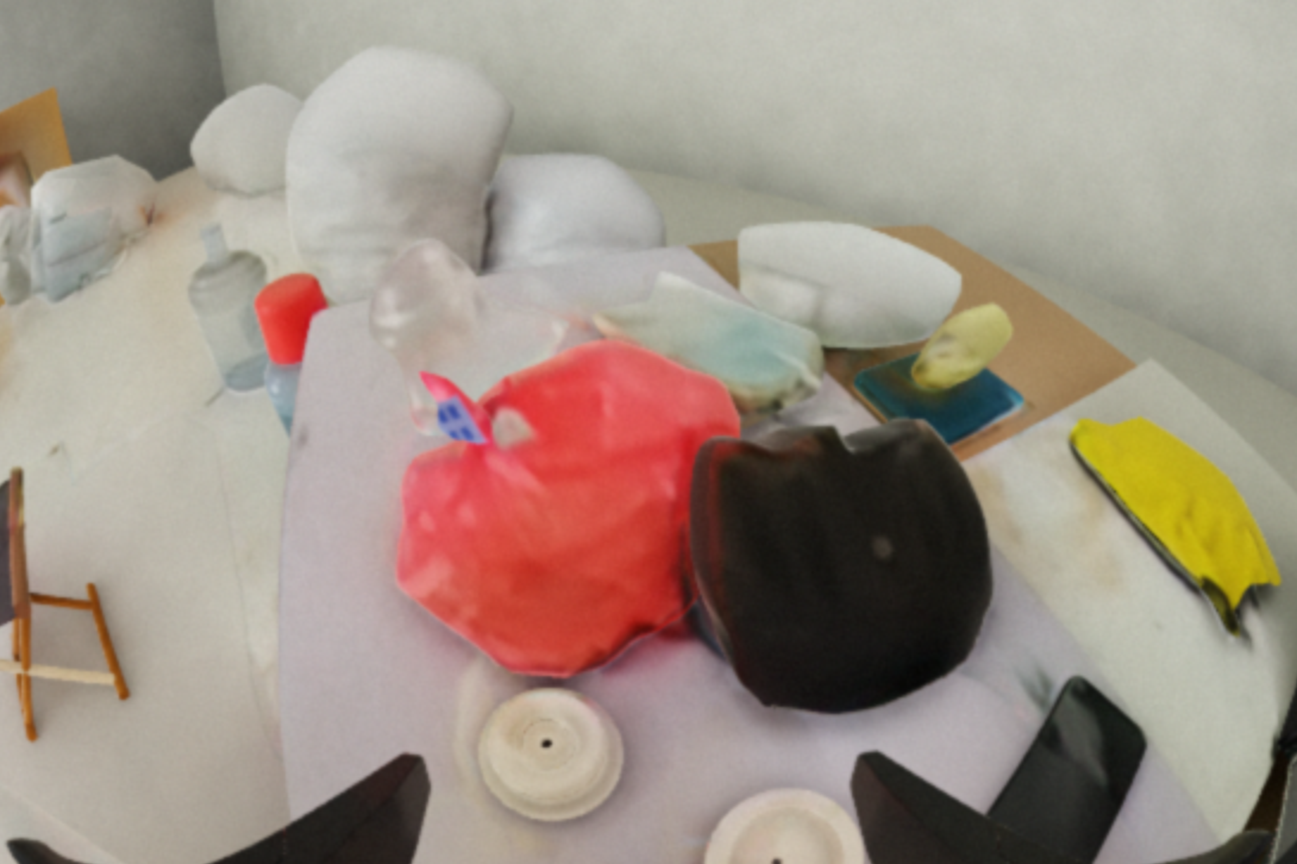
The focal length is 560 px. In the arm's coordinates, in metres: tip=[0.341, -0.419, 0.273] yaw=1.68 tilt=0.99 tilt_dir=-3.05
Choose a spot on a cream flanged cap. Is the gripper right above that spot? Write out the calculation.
Cream flanged cap: pixel (779, 822)
Spot straight below the gripper: (627, 852)
Gap right in the picture ≈ 0.072 m
Gap up in the picture ≈ 0.010 m
Picture right, in the arm's axes = (cos(yaw), sin(yaw)) = (cos(1.68), sin(1.68)) = (-0.109, 0.994)
Picture up, in the arm's axes = (-sin(yaw), cos(yaw)) = (-0.994, -0.109)
Move = gap right × picture right + gap up × picture up = 0.072 × (-0.109, 0.994) + 0.010 × (-0.994, -0.109) = (-0.018, 0.070) m
Goal = tip + move = (0.341, -0.419) + (-0.018, 0.070) = (0.323, -0.349) m
Distance to move = √((-0.018)² + 0.070²) = 0.072 m
Lined up (within 0.02 m)? 0.072 ≥ 0.02, so no
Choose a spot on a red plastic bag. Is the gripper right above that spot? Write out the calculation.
Red plastic bag: pixel (550, 555)
Spot straight below the gripper: (627, 852)
Gap right in the picture ≈ -0.042 m
Gap up in the picture ≈ 0.146 m
Picture right, in the arm's axes = (cos(yaw), sin(yaw)) = (cos(1.68), sin(1.68)) = (-0.109, 0.994)
Picture up, in the arm's axes = (-sin(yaw), cos(yaw)) = (-0.994, -0.109)
Move = gap right × picture right + gap up × picture up = -0.042 × (-0.109, 0.994) + 0.146 × (-0.994, -0.109) = (-0.141, -0.058) m
Goal = tip + move = (0.341, -0.419) + (-0.141, -0.058) = (0.200, -0.477) m
Distance to move = √((-0.141)² + (-0.058)²) = 0.152 m
Lined up (within 0.02 m)? 0.152 ≥ 0.02, so no
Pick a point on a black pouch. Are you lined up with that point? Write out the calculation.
Black pouch: pixel (862, 546)
Spot straight below the gripper: (627, 852)
Gap right in the picture ≈ 0.126 m
Gap up in the picture ≈ 0.144 m
Picture right, in the arm's axes = (cos(yaw), sin(yaw)) = (cos(1.68), sin(1.68)) = (-0.109, 0.994)
Picture up, in the arm's axes = (-sin(yaw), cos(yaw)) = (-0.994, -0.109)
Move = gap right × picture right + gap up × picture up = 0.126 × (-0.109, 0.994) + 0.144 × (-0.994, -0.109) = (-0.157, 0.110) m
Goal = tip + move = (0.341, -0.419) + (-0.157, 0.110) = (0.184, -0.309) m
Distance to move = √((-0.157)² + 0.110²) = 0.192 m
Lined up (within 0.02 m)? 0.192 ≥ 0.02, so no
